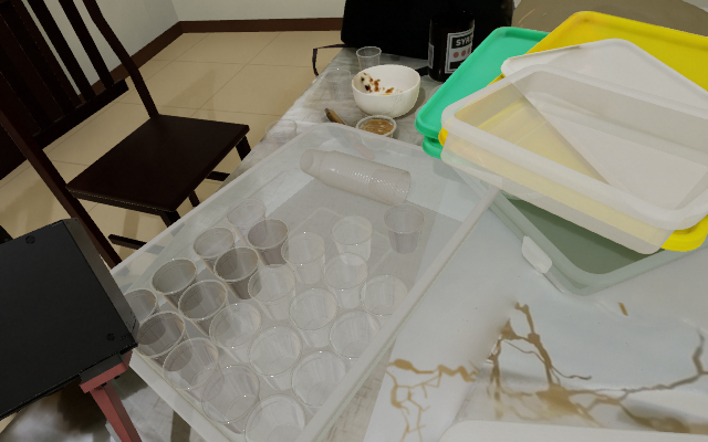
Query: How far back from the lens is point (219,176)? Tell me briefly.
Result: It's about 1595 mm away.
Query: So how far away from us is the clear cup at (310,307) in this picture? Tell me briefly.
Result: It's roughly 387 mm from the lens.
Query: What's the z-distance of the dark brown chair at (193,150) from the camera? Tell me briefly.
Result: 1307 mm.
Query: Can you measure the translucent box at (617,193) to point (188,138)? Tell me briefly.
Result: My estimate is 1328 mm.
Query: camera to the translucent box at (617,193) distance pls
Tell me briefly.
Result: Roughly 259 mm.
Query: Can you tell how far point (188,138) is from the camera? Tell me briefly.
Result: It's about 1362 mm away.
